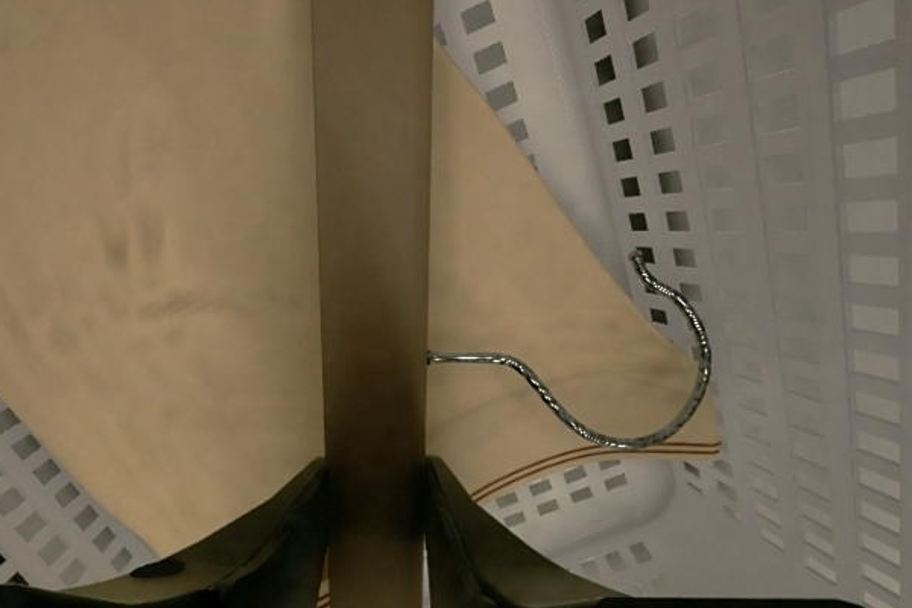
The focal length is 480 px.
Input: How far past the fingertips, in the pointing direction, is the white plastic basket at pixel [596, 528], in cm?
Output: About 0.9 centimeters.
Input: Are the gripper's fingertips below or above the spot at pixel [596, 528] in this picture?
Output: In the picture, the gripper's fingertips are above the spot at pixel [596, 528].
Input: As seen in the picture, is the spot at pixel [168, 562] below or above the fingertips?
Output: The spot at pixel [168, 562] appears below the fingertips in the picture.
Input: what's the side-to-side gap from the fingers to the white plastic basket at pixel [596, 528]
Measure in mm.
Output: Roughly 88 millimeters right for the white plastic basket at pixel [596, 528].
